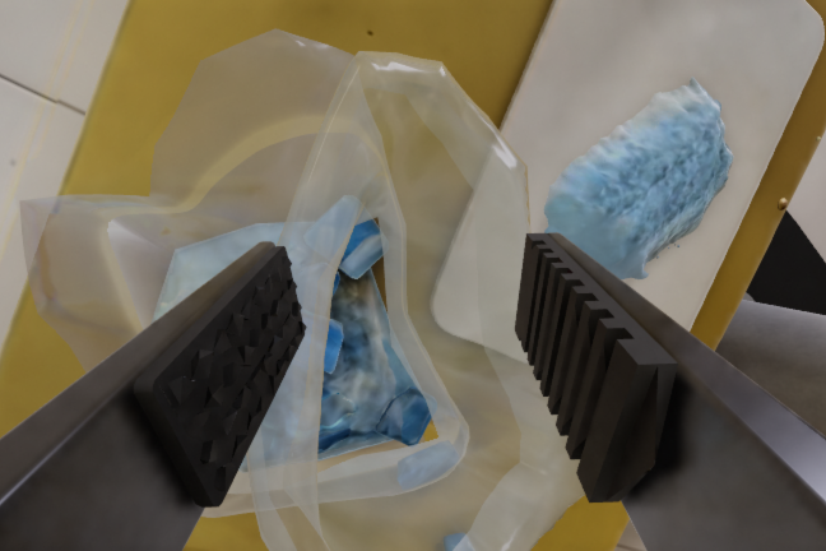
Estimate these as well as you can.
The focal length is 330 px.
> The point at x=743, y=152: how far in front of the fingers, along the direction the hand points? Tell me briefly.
18.2 centimetres in the pointing direction.
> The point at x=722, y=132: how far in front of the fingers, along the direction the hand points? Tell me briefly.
16.4 centimetres in the pointing direction.
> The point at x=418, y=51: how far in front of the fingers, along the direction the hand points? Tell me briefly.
15.9 centimetres in the pointing direction.
